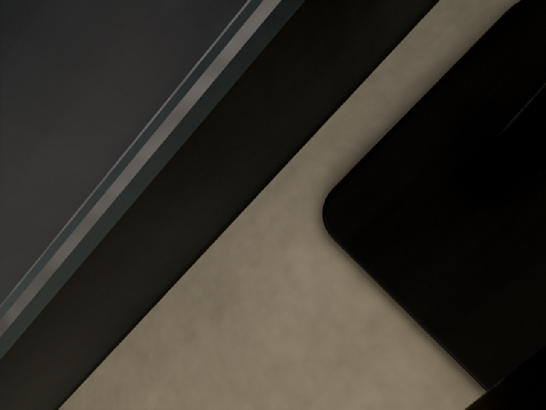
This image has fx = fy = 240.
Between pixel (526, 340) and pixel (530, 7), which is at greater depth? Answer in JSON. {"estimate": "pixel (530, 7)"}
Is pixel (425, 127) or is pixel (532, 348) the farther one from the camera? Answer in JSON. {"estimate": "pixel (425, 127)"}
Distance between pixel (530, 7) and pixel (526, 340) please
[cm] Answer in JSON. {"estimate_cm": 22.2}
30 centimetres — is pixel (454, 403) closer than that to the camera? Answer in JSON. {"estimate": true}
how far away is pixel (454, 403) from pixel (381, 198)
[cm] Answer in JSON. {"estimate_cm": 13.5}
